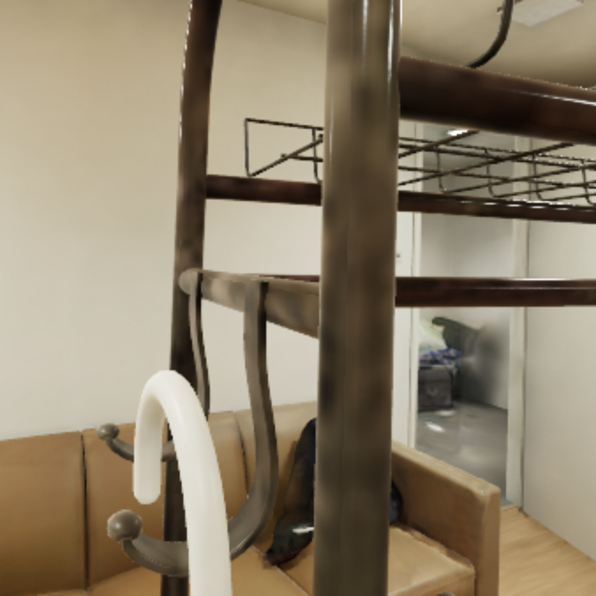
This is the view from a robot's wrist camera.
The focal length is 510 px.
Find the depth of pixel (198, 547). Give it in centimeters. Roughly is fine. About 8 centimeters.
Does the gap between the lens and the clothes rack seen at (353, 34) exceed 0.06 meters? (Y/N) Y.
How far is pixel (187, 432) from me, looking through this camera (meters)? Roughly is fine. About 0.09 meters.
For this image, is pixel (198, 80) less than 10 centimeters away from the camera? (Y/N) N.
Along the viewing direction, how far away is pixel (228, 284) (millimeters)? About 220 millimeters.
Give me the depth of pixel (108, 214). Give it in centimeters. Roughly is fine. About 188 centimeters.
